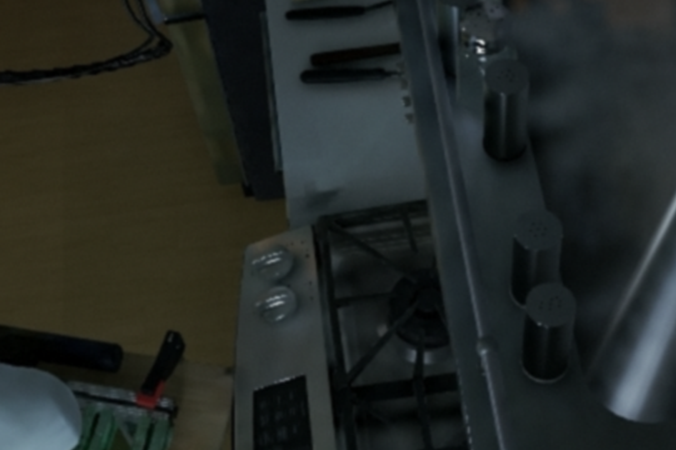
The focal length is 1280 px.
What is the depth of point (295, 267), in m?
1.811
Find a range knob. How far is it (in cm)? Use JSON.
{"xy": [278, 300], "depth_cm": 176.2}
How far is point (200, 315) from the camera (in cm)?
282.2
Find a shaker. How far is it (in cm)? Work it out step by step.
Pixel: (540, 354)
Edges: (524, 331), (572, 334)
Size in the image = √((572 − 524)² + (334 − 331)²) = 48 px
Real size ≈ 3.0 cm
Depth = focal length × real size ÷ size in the image = 1280 × 3.0 ÷ 48 = 80.0 cm
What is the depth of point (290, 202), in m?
1.892
